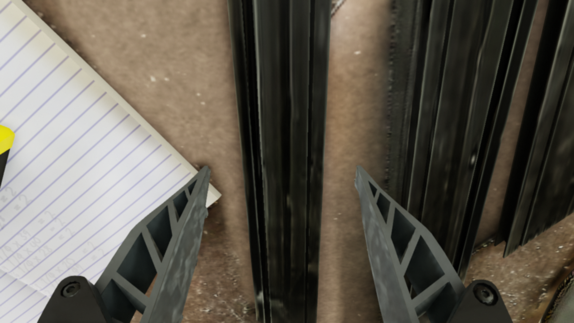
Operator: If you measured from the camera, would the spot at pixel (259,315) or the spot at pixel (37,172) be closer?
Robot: spot at pixel (37,172)
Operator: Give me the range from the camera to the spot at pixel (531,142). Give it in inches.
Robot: 6.8
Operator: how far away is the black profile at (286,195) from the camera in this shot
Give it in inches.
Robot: 7.5
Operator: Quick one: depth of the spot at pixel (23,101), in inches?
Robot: 6.4
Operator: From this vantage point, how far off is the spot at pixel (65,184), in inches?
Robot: 7.2
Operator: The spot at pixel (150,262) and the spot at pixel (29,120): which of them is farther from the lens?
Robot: spot at pixel (29,120)
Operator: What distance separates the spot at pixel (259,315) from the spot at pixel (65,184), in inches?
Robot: 6.1
